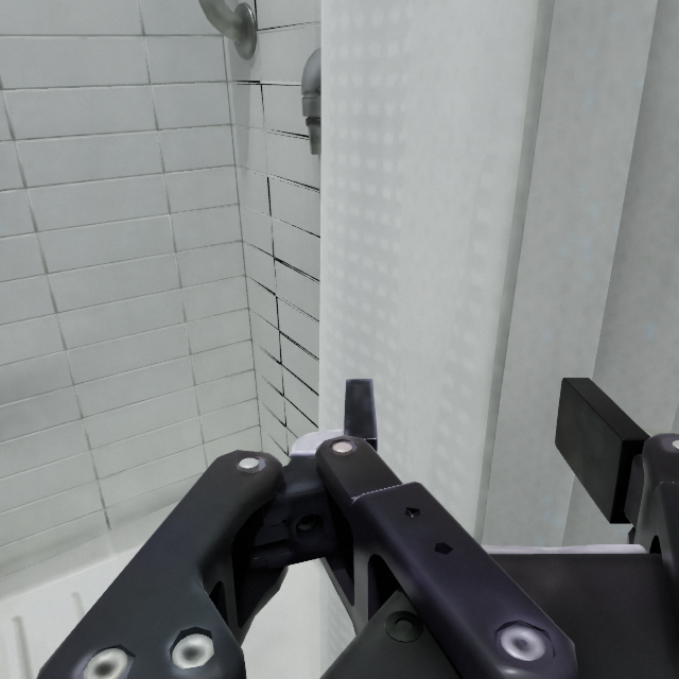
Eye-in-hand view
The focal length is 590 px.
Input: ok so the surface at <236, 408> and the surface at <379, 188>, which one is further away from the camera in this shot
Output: The surface at <236, 408>.
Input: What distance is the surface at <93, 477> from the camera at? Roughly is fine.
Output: 120 centimetres.
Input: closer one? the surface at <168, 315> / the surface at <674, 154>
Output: The surface at <674, 154>.
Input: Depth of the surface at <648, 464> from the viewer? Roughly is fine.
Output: 11 centimetres.
